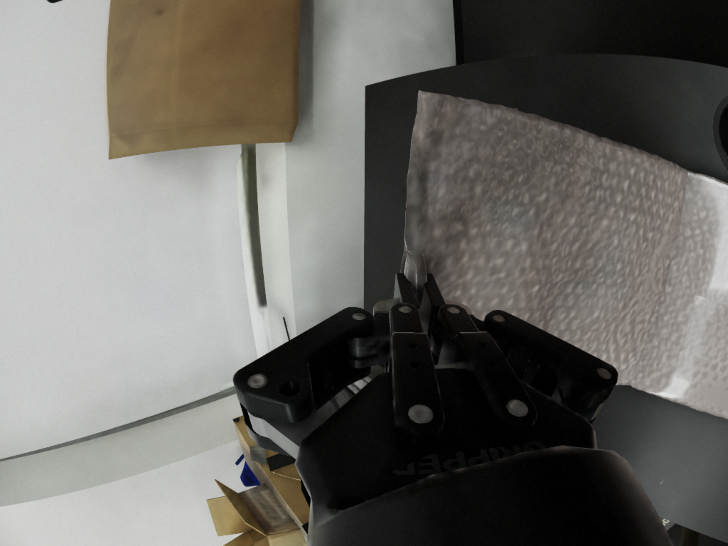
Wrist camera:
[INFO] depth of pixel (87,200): 56.3 cm.
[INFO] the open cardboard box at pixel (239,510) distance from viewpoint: 49.2 cm.
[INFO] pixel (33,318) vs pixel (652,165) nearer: Pixel (652,165).
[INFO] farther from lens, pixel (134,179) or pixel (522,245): Pixel (134,179).
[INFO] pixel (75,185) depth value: 53.1 cm.
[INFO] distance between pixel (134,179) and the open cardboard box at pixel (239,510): 79.7 cm.
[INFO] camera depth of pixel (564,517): 2.7 cm.
